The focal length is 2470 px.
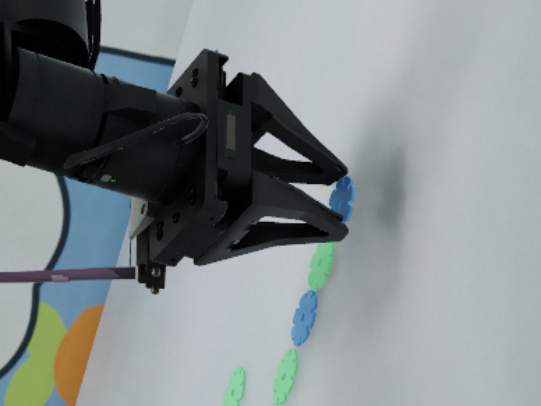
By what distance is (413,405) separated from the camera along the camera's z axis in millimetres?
1239

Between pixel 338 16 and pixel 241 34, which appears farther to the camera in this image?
pixel 241 34

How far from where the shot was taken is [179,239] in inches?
50.47

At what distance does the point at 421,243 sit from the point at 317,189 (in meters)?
0.191

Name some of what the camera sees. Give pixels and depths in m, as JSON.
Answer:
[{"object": "green snowflake block", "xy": [322, 256], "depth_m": 1.422}, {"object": "blue snowflake block", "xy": [347, 196], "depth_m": 1.338}]

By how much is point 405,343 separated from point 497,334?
4.42 inches

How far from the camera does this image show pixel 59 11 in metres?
1.292

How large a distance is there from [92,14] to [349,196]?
169 millimetres

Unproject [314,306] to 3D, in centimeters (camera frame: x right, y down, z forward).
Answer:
(2.5, 5.9, 141.1)

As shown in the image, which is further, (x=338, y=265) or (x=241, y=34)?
(x=241, y=34)

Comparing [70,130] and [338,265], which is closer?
[70,130]

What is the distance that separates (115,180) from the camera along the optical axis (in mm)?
1276

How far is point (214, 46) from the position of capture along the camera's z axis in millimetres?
1773

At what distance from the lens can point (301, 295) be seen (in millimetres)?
1444

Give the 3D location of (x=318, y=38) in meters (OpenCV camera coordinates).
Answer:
(0.030, -0.103, 1.550)

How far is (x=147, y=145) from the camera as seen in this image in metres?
1.269

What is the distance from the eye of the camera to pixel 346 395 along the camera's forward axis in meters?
1.330

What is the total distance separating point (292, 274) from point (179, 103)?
213mm
